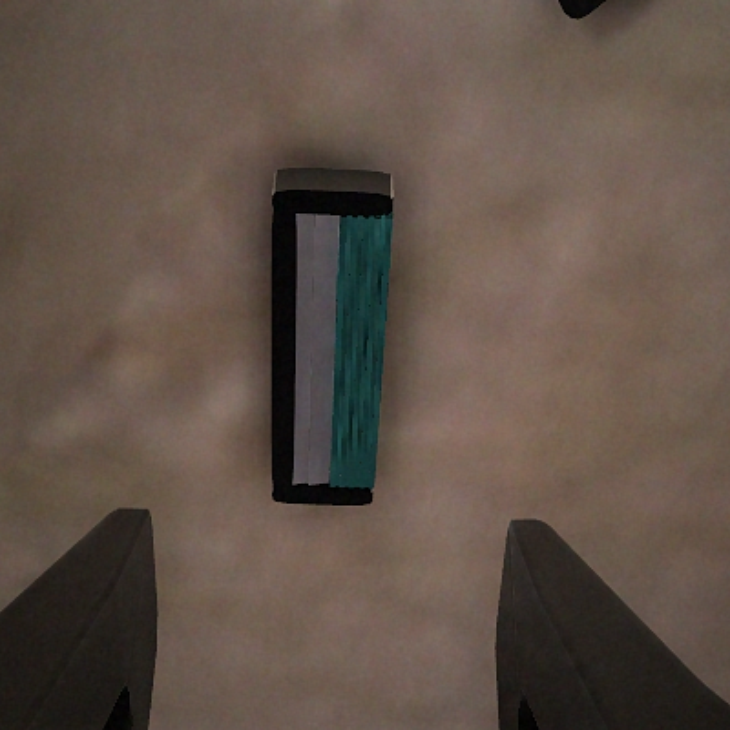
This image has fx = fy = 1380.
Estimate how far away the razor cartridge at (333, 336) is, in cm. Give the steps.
Physical size ~ 1.1 cm
Opposite edges: (271, 336), (384, 336)
Apparent size = 384 - 271 = 113 px
Distance = focal length * physical size / apparent size = 1380 * 1.1 / 113 = 13.4 cm
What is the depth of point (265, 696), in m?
0.178
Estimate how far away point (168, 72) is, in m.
0.119
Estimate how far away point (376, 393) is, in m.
0.138
